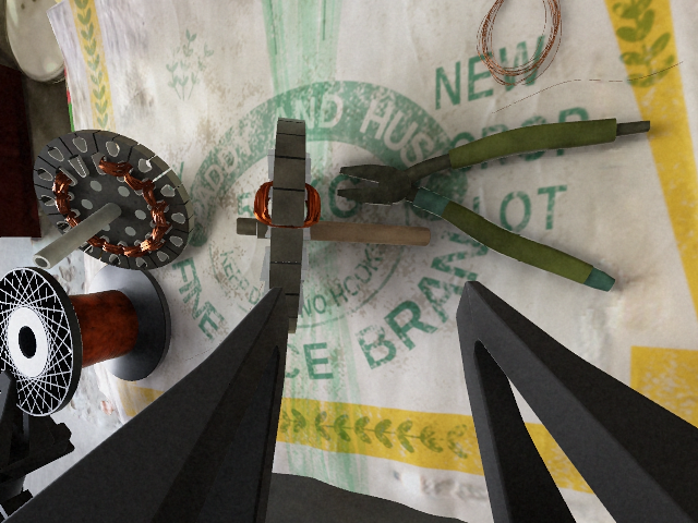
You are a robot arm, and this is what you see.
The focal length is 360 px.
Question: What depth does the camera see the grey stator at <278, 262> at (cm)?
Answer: 16.0 centimetres

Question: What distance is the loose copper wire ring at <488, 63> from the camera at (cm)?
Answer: 21.5 centimetres

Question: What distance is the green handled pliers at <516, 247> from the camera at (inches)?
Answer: 8.1 inches

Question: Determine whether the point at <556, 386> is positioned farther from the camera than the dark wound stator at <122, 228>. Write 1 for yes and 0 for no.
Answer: 0

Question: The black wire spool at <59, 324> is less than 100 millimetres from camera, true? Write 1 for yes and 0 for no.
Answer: 0

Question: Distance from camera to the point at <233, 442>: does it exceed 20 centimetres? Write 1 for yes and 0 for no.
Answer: 0

